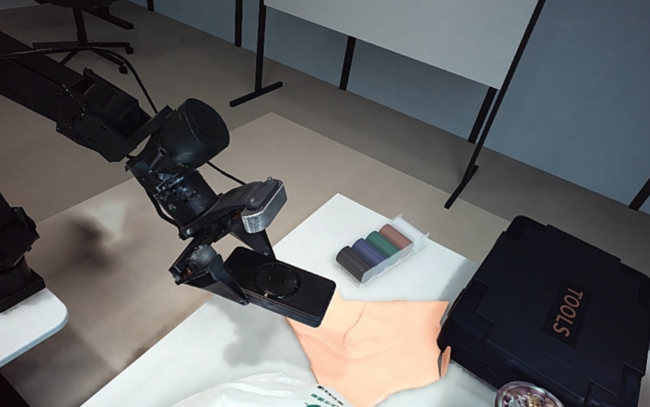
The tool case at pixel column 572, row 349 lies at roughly 626 mm from the camera.
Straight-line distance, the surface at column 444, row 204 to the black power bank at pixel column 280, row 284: 1972 mm.
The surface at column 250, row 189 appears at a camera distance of 487 mm.
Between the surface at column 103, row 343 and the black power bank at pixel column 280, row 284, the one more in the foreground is the black power bank at pixel column 280, row 284.
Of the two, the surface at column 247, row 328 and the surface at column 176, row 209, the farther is the surface at column 247, row 328.
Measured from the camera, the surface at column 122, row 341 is 1443 mm away.
